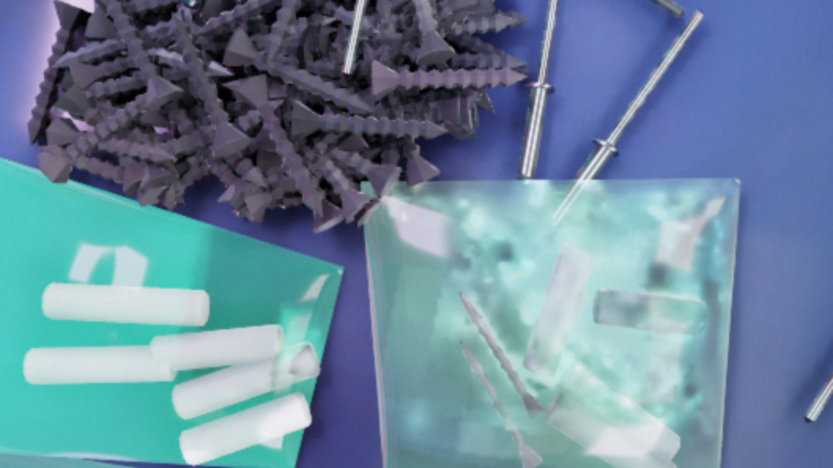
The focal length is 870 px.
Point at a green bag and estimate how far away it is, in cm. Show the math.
Pixel: (509, 286)
Endpoints: (373, 340), (729, 340)
Span in pixels = 729 - 373 = 356 px
True span: about 6.3 cm
Depth = focal length * true span / span in pixels = 870 * 6.3 / 356 = 15.4 cm
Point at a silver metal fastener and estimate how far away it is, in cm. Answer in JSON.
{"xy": [537, 111], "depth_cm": 15.9}
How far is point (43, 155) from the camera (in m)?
0.158
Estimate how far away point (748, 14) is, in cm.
16.4
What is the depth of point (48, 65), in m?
0.164
